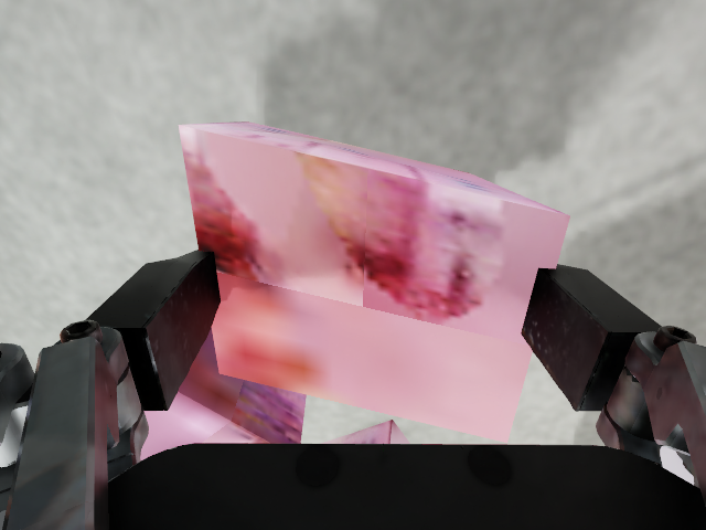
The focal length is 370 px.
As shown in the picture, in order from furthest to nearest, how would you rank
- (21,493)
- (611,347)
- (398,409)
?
(398,409) → (611,347) → (21,493)

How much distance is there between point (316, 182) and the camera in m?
0.090

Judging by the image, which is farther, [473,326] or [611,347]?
[473,326]

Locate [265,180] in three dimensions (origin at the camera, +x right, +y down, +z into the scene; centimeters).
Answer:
(-2.2, -2.1, 9.1)

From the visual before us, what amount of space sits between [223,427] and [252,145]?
142 mm

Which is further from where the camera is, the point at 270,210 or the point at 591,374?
the point at 270,210

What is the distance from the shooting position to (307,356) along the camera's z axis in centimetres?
11.3

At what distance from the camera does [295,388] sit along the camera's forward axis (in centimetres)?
11.9

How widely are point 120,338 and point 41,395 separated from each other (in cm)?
2.2

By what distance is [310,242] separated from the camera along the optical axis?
0.317 ft

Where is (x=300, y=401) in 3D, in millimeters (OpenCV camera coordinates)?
(-29, 76, 206)

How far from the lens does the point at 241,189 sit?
93 millimetres

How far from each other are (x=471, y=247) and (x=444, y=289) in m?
0.013

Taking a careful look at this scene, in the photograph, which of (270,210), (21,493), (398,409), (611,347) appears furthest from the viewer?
(398,409)

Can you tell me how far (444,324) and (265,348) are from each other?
0.177 feet

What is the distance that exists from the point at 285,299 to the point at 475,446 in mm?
71

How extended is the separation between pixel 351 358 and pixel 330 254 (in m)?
0.034

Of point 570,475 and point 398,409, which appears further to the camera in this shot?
point 398,409

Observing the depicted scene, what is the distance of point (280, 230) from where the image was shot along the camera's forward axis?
96mm

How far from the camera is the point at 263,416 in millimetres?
185

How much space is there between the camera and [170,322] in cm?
7.5

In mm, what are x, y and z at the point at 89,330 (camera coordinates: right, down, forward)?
(-41, 10, 58)

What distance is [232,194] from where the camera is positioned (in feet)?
0.308
